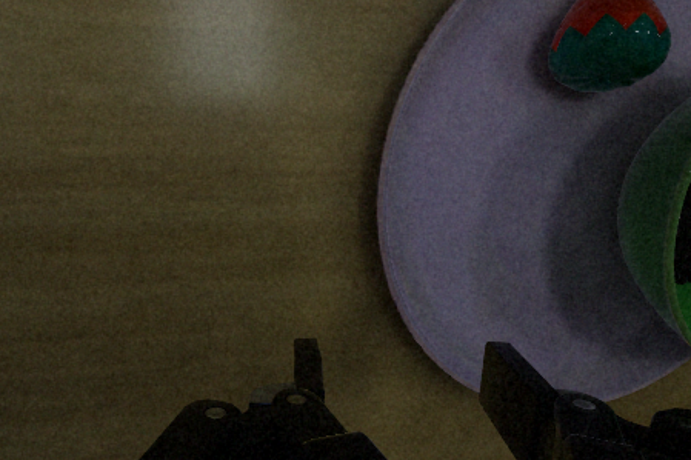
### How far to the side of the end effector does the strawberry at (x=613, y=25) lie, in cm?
9.7 cm to the right

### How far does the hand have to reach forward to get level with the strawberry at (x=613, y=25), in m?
about 0.087 m

